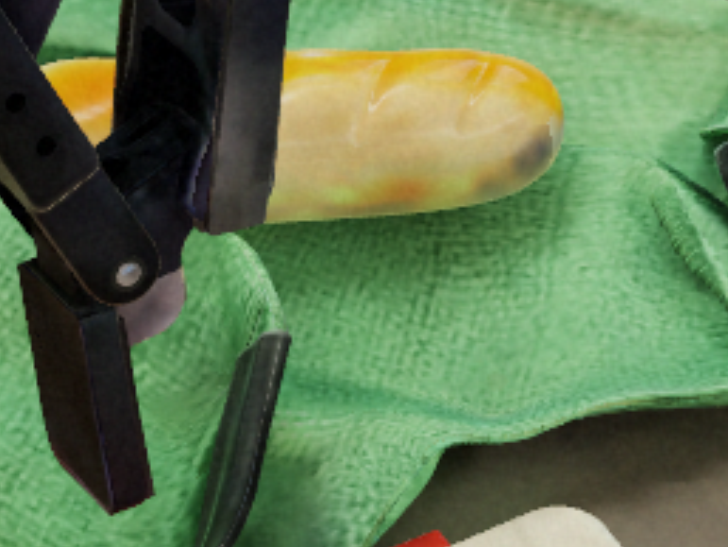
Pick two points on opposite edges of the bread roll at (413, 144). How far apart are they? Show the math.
True span ≈ 3.0 cm
Edges: (413, 51), (413, 211)
Span in the image = 211 − 51 = 160 px
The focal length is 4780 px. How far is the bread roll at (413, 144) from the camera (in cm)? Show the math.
Depth = focal length × true span ÷ span in the image = 4780 × 3.0 ÷ 160 = 89.6 cm
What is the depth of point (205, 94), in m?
0.704
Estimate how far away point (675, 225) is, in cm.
89.6
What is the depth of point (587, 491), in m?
0.869
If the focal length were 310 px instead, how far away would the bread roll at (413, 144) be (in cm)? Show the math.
Depth = focal length × true span ÷ span in the image = 310 × 3.0 ÷ 160 = 5.8 cm
